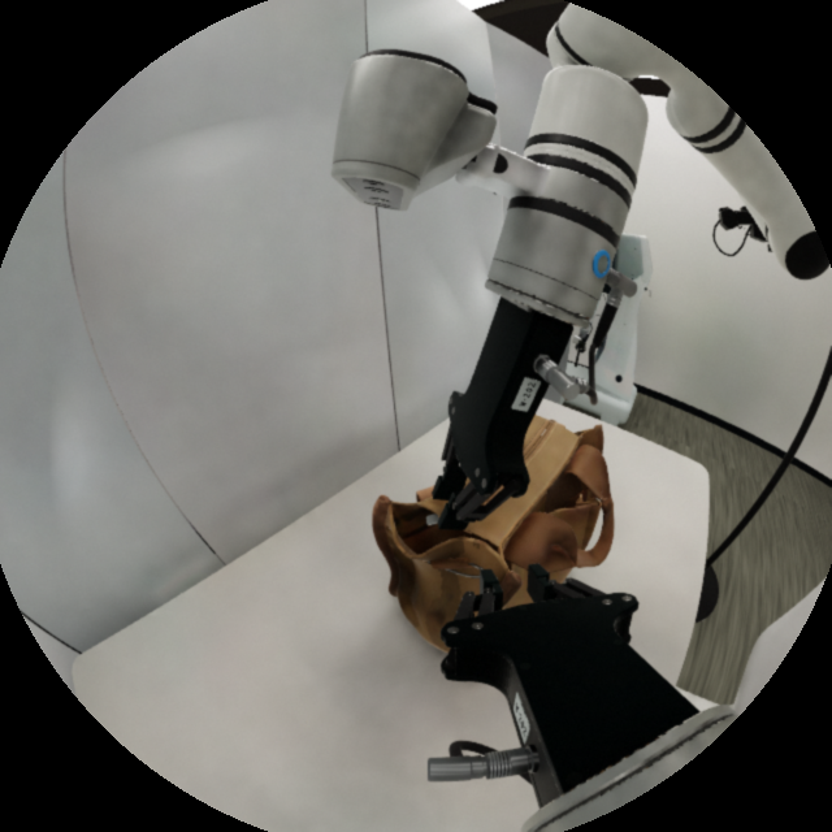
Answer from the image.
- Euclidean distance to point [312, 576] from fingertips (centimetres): 31.0
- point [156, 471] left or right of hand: left
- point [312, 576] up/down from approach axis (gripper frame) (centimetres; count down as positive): 9.8
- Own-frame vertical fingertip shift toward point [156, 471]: up
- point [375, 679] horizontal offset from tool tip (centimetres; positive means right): -10.9
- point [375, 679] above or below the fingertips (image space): below
